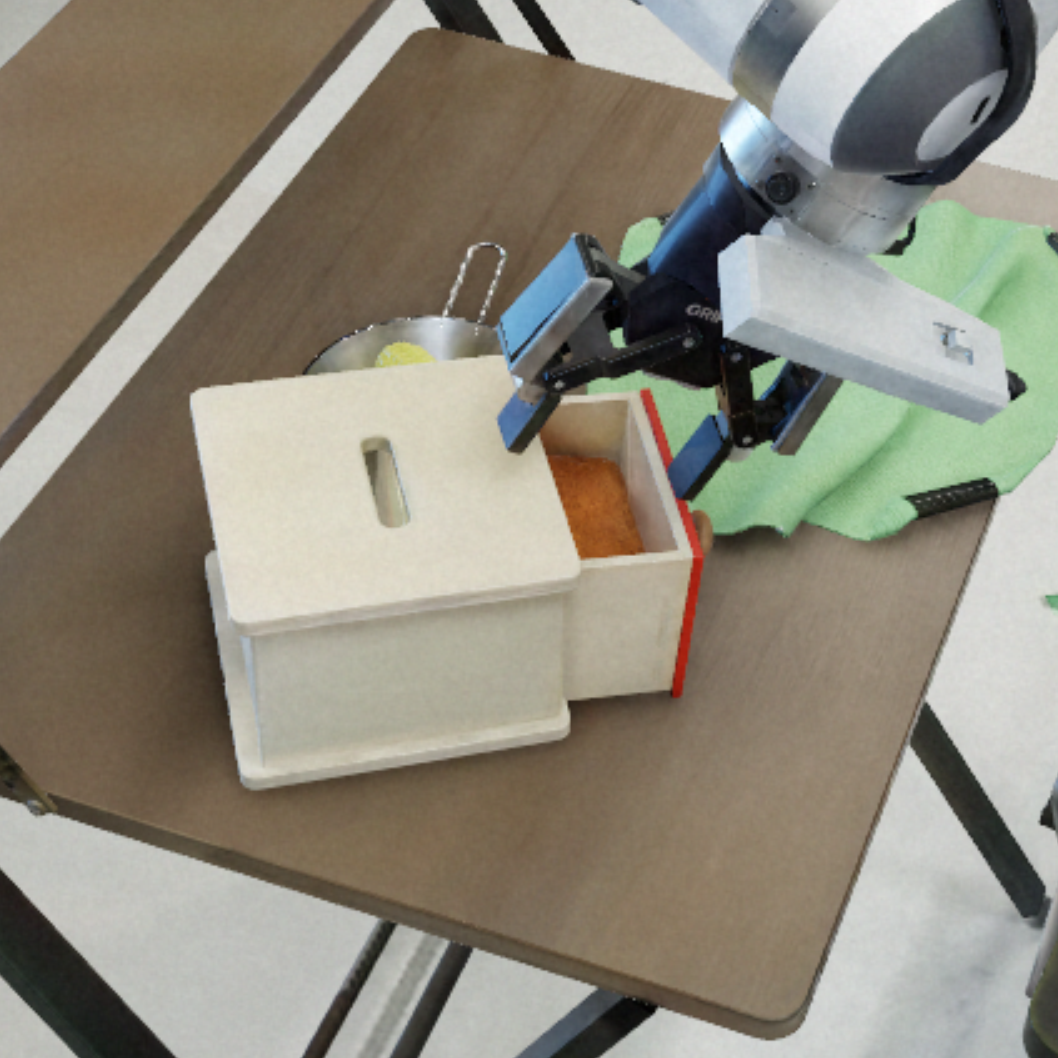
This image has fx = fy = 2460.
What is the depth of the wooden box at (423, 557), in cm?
109.2
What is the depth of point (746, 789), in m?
1.116
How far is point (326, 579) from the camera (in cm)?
103.9
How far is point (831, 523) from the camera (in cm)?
124.4
